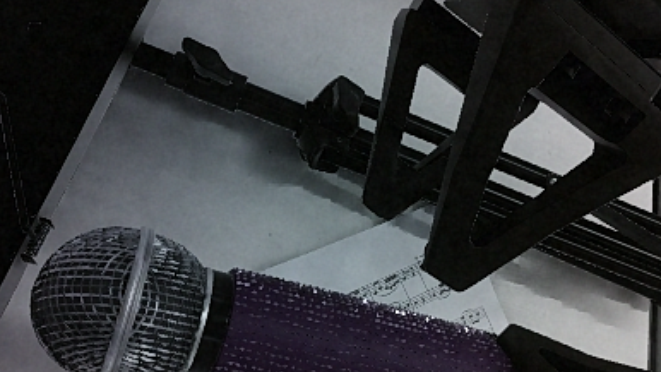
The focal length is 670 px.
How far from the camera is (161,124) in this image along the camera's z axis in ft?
1.383

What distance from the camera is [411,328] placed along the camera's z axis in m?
0.235

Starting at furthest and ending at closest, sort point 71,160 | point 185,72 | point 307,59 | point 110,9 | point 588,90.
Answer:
point 307,59
point 185,72
point 110,9
point 71,160
point 588,90

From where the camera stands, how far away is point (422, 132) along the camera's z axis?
0.429 meters

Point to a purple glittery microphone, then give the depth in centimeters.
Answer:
[184,306], 20.4 centimeters

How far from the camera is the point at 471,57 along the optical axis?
26.6 centimetres

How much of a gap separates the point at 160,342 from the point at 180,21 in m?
0.297

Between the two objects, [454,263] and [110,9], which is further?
[110,9]

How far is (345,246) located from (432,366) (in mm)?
211

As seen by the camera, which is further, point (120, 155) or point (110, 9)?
point (120, 155)

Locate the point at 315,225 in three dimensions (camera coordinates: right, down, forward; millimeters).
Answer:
(-9, 26, 439)

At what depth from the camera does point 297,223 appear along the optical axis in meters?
0.434

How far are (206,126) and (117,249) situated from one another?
0.777 ft

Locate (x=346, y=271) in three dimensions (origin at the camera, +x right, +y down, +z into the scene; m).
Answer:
(0.011, 0.056, 0.434)

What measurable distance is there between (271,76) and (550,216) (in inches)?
11.94

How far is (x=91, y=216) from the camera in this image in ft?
1.274

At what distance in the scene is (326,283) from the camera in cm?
42.6

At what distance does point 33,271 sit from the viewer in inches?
14.48
